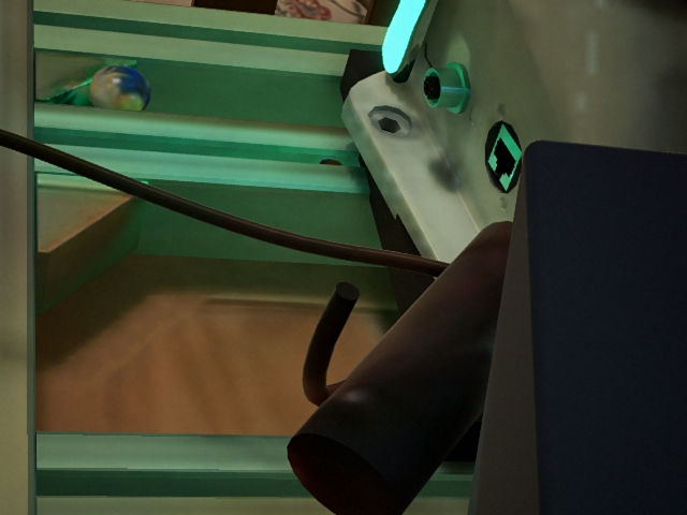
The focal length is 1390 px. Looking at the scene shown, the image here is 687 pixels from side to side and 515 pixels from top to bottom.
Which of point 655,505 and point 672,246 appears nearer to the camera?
point 655,505

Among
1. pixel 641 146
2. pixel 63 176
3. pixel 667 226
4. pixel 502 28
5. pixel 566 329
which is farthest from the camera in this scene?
pixel 63 176

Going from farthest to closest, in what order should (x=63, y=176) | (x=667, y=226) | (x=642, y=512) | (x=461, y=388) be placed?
(x=63, y=176), (x=461, y=388), (x=667, y=226), (x=642, y=512)

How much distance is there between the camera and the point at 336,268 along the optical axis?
52.1 centimetres

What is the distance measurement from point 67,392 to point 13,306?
43 mm

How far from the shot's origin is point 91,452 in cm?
39.1

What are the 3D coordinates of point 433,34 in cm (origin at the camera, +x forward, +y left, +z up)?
(48.5, -3.1, 7.8)

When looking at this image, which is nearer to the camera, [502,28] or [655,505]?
[655,505]

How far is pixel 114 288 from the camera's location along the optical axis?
0.488 meters

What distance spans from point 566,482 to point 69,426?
0.296m

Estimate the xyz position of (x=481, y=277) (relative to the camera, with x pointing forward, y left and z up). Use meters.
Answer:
(0.361, -0.036, -0.005)

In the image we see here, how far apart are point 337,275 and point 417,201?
0.213 feet

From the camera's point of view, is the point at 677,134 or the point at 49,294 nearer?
the point at 677,134

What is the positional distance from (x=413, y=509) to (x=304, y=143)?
0.160 m

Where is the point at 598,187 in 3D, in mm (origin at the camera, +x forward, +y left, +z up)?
(215, -39, 11)

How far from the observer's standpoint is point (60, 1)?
53.6 centimetres

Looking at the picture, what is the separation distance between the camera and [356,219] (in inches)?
19.97

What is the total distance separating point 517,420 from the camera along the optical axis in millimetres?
199

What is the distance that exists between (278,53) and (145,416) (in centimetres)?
16.7

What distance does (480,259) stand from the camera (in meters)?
0.366

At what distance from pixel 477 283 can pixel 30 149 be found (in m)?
0.132

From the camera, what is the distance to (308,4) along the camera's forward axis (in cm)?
71.4

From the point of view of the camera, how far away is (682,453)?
0.178m
